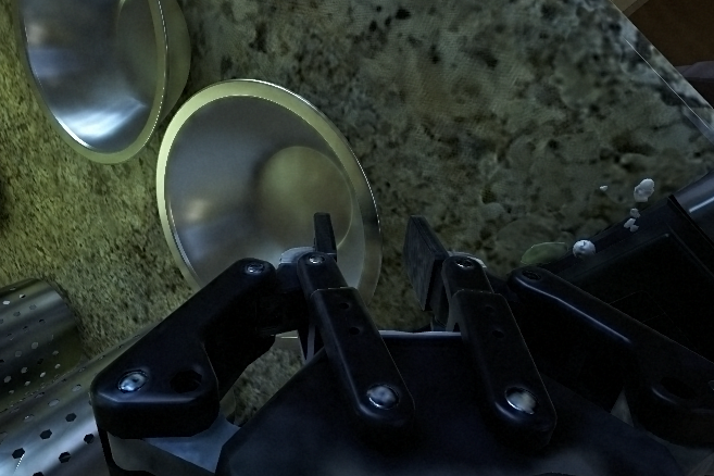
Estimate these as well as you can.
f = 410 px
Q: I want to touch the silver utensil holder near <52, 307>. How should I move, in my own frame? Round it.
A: left by 0.30 metres / down by 0.19 metres / forward by 0.21 metres
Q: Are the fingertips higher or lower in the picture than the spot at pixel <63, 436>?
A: higher
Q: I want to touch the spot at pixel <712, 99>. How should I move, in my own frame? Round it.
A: right by 0.22 metres / up by 0.04 metres / forward by 0.10 metres
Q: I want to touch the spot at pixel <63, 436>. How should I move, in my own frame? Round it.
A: left by 0.17 metres / down by 0.14 metres / forward by 0.02 metres
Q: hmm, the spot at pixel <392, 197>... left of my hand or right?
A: right
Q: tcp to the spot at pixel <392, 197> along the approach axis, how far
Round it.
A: 0.05 metres
